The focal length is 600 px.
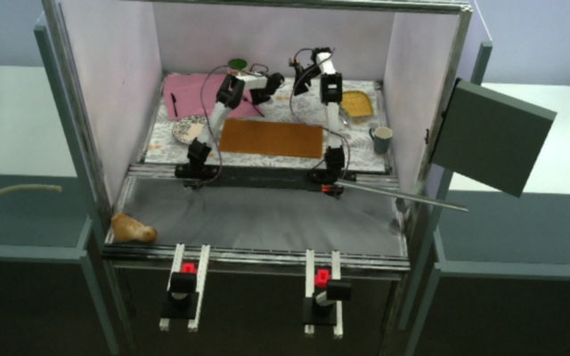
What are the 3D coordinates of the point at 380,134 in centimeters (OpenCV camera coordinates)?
(44.8, -20.2, 280.2)

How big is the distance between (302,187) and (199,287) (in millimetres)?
682

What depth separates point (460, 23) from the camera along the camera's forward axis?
178.1cm

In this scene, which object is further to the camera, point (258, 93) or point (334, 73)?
point (258, 93)

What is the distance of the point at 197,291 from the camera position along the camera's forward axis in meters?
2.199

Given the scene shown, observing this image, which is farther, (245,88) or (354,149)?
(354,149)

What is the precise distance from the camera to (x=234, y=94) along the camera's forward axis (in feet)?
8.408

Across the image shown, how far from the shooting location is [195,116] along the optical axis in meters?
2.939

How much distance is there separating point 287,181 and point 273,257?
1.408 ft

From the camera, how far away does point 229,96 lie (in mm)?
2574

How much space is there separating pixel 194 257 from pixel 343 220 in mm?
635

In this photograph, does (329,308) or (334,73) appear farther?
(334,73)

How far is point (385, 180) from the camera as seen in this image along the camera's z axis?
8.827 ft

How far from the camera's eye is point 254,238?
2.429m

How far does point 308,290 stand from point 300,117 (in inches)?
41.56

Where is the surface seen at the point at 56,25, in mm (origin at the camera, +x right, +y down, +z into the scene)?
(-714, -477, 1870)

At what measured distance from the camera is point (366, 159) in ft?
9.122
